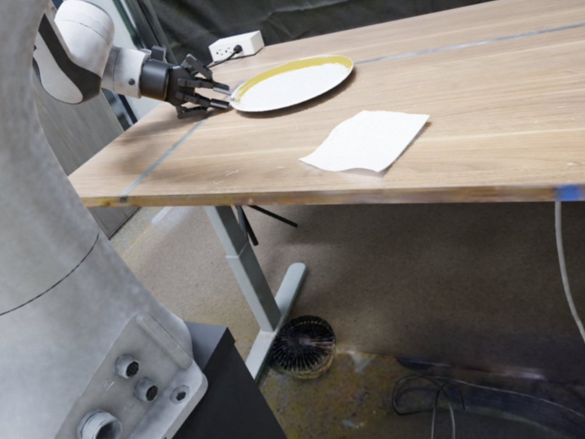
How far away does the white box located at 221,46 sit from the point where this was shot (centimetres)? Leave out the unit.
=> 125.0
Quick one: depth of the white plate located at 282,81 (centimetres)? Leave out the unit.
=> 97.6
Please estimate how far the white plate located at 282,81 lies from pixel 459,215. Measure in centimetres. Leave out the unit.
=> 110.8
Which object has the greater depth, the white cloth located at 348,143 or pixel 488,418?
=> pixel 488,418
